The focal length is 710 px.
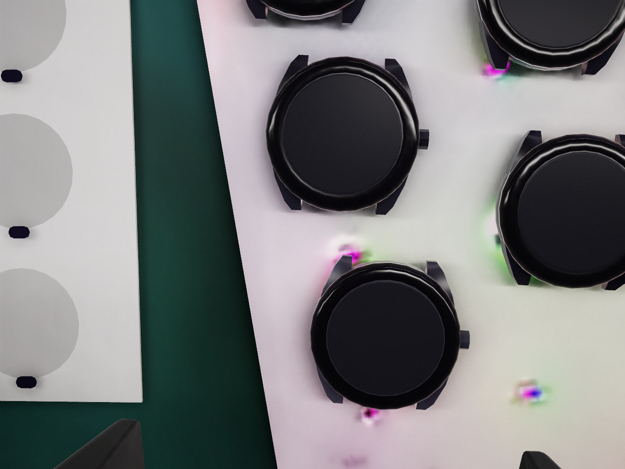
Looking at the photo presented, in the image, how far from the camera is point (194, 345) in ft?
0.709

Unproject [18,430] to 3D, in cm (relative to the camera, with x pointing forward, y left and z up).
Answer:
(22.2, 9.2, -6.1)

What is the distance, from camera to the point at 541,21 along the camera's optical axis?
176mm

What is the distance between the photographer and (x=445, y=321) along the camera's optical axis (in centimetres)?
18.5

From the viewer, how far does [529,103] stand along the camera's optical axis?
0.625ft

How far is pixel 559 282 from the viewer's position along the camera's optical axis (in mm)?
182

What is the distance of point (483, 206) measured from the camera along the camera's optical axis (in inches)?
7.64

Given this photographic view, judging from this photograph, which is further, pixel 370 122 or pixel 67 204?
pixel 67 204

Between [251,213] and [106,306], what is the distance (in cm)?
5.5

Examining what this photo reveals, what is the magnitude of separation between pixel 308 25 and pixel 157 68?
4.8 cm

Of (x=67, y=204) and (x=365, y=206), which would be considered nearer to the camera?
(x=365, y=206)

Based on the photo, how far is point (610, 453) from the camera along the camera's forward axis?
0.652 ft

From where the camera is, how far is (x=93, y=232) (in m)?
0.212

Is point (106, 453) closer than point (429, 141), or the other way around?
point (106, 453)

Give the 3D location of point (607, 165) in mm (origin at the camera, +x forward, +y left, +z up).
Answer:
(179, -74, 17)

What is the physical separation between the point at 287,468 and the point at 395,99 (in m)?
0.109

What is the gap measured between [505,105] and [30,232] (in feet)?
0.469
